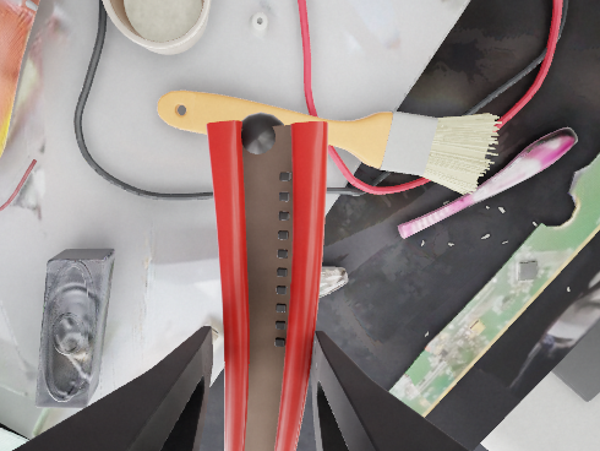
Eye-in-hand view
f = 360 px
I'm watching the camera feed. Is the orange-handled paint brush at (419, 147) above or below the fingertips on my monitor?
above

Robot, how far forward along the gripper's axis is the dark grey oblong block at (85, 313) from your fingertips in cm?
6.3

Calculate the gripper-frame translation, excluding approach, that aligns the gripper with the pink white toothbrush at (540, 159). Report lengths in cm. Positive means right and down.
[+16.0, -2.9]

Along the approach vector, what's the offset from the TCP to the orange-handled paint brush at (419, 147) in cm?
10.7

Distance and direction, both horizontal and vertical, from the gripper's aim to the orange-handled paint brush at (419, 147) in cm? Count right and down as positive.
[+7.9, -4.0]

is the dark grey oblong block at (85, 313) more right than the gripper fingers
no

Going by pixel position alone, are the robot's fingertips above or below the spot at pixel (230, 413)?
above

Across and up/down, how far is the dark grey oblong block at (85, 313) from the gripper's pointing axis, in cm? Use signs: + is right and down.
[-9.4, +3.6]

